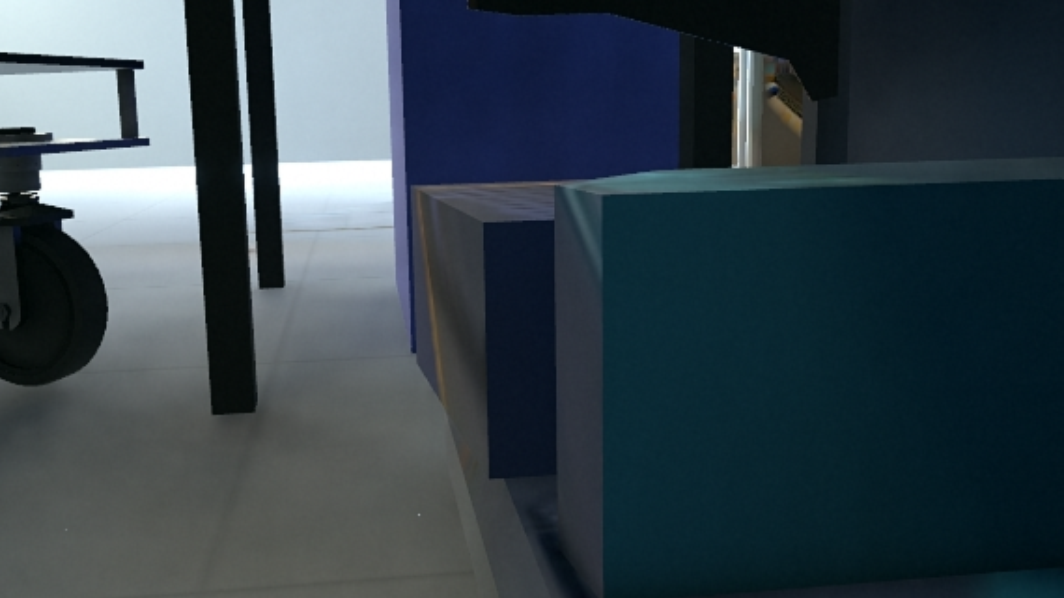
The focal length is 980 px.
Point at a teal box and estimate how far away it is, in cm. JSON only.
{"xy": [719, 303], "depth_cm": 29.9}
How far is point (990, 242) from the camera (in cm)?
30.6
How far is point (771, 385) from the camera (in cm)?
30.5
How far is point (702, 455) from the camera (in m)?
0.306
